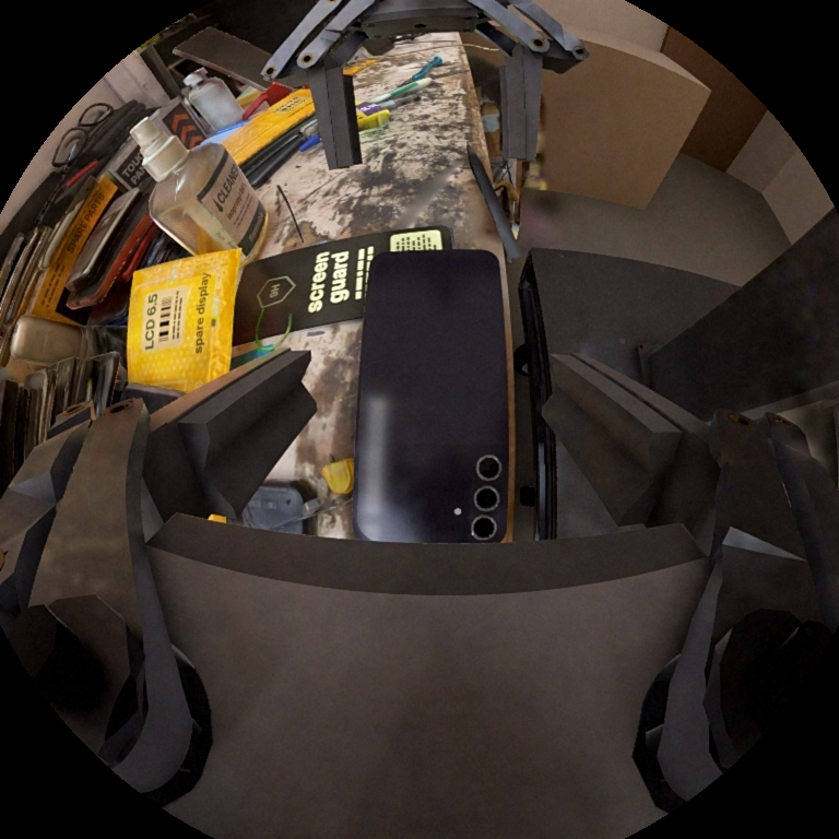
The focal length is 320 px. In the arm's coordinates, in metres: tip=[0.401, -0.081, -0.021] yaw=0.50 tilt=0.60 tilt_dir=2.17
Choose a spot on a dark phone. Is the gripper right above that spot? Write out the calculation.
Dark phone: pixel (458, 402)
Spot straight below the gripper: (435, 399)
Gap right in the picture ≈ 0.011 m
Gap up in the picture ≈ -0.001 m
Picture right, in the arm's axes = (cos(yaw), sin(yaw)) = (cos(0.50), sin(0.50)) = (0.878, 0.479)
Picture up, in the arm's axes = (-sin(yaw), cos(yaw)) = (-0.479, 0.878)
Move = gap right * picture right + gap up * picture up = 0.011 * (0.878, 0.479) + (-0.001) * (-0.479, 0.878) = (0.010, 0.004) m
Goal = tip + move = (0.401, -0.081) + (0.010, 0.004) = (0.411, -0.077) m
Length of the move = sqrt(0.010^2 + 0.004^2) = 0.011 m
Lined up (within 0.02 m)? 0.011 < 0.02, so yes
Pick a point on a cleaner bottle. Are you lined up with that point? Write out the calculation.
Cleaner bottle: pixel (199, 205)
Spot straight below the gripper: (435, 399)
Gap right in the picture ≈ -0.137 m
Gap up in the picture ≈ 0.109 m
Picture right, in the arm's axes = (cos(yaw), sin(yaw)) = (cos(0.50), sin(0.50)) = (0.878, 0.479)
Picture up, in the arm's axes = (-sin(yaw), cos(yaw)) = (-0.479, 0.878)
Move = gap right * picture right + gap up * picture up = -0.137 * (0.878, 0.479) + 0.109 * (-0.479, 0.878) = (-0.172, 0.030) m
Goal = tip + move = (0.401, -0.081) + (-0.172, 0.030) = (0.229, -0.051) m
Length of the move = sqrt((-0.172)^2 + 0.030^2) = 0.175 m
Lined up (within 0.02 m)? 0.175 >= 0.02, so no
